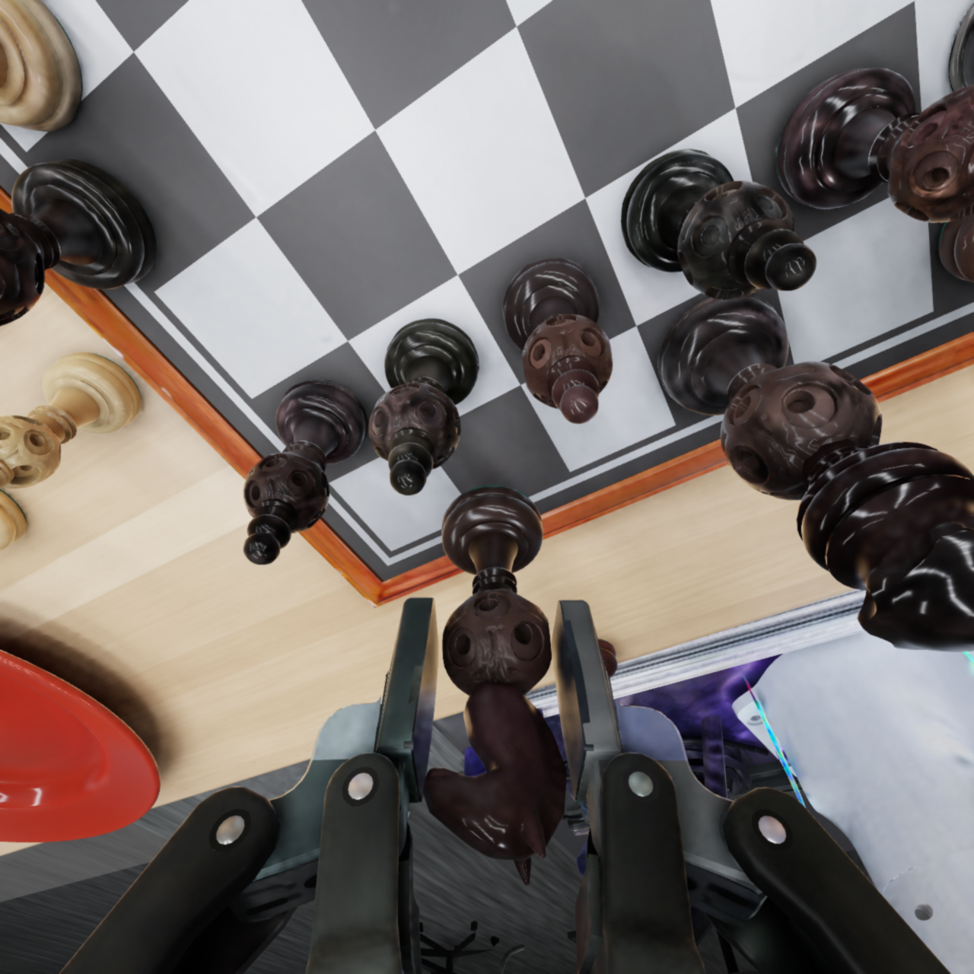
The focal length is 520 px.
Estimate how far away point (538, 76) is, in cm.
12.3
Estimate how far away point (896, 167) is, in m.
0.097
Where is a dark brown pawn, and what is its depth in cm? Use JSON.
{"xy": [580, 351], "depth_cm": 10.8}
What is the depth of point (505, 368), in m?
0.165
